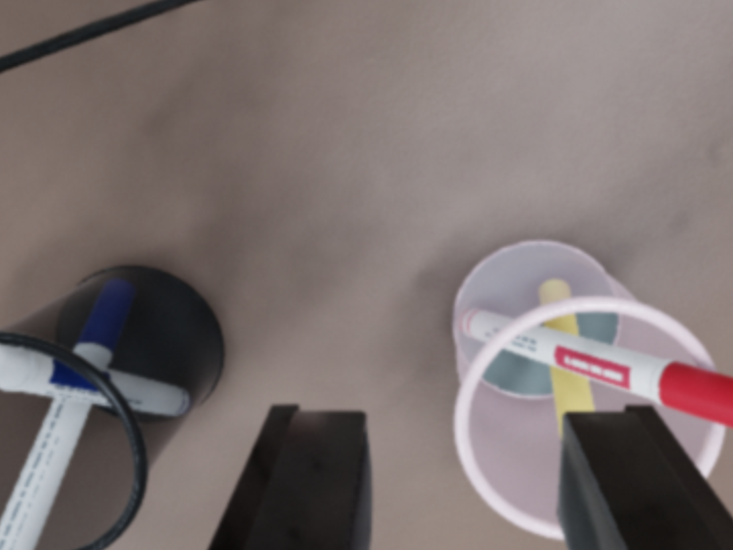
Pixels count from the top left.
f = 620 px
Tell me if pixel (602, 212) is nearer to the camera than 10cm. No.
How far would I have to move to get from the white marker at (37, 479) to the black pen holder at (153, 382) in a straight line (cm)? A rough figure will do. Roughly 5cm.
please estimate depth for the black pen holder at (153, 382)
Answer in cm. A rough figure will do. Roughly 25cm.
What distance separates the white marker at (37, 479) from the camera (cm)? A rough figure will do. Roughly 24cm.
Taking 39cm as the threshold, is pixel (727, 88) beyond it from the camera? No.
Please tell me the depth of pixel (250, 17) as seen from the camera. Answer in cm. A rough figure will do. Roughly 27cm.
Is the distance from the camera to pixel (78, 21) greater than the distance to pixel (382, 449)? No.
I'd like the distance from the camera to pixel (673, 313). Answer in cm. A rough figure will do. Roughly 29cm.
